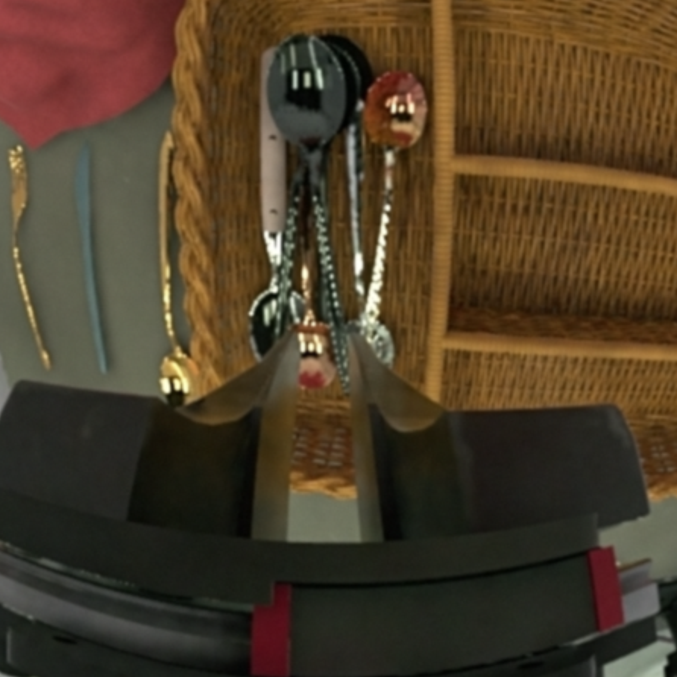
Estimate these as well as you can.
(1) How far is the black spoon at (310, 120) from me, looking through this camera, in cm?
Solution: 18.1
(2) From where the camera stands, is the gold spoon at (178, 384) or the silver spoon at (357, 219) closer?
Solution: silver spoon
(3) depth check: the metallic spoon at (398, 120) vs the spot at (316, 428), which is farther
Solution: spot at (316, 428)
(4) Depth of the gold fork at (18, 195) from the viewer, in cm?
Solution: 26.0
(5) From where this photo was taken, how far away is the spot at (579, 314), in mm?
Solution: 210
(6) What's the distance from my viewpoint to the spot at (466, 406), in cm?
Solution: 25.3
